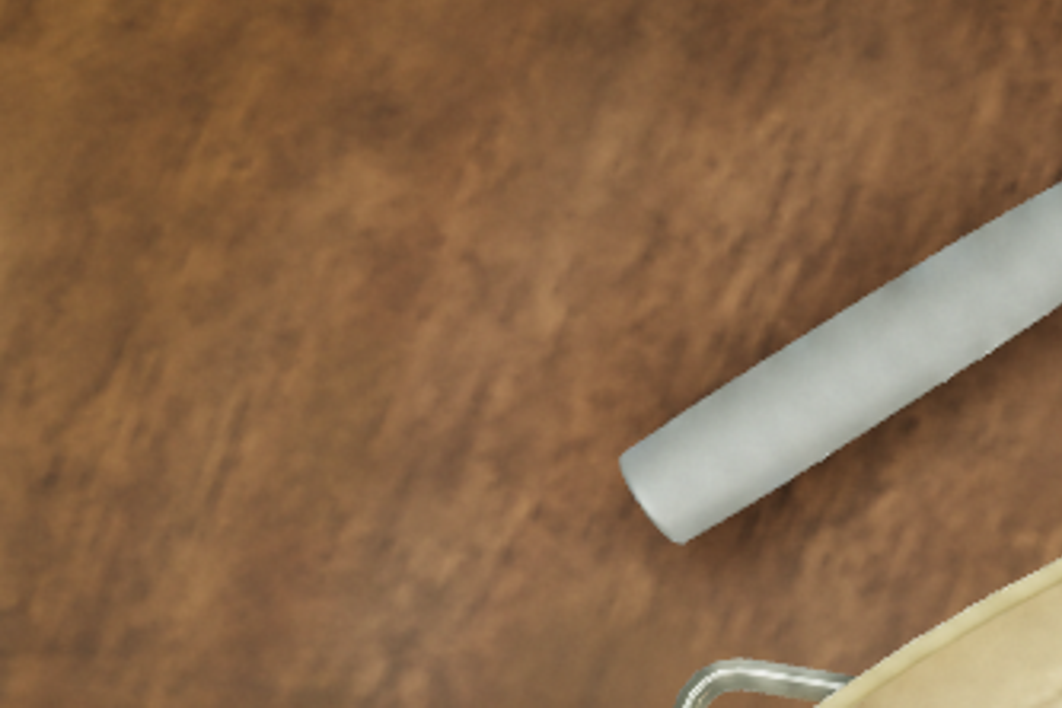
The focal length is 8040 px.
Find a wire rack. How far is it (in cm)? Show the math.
Pixel: (770, 677)
Opposite edges: (686, 684), (844, 675)
Size in pixels = √((844 − 686)² + (684 − 675)²) = 158 px
Physical size ≈ 1.6 cm
Distance = focal length × physical size ÷ size in pixels = 8040 × 1.6 ÷ 158 = 81.4 cm
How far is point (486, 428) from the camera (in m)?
1.028
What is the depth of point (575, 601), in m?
1.019
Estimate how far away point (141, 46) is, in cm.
105.1
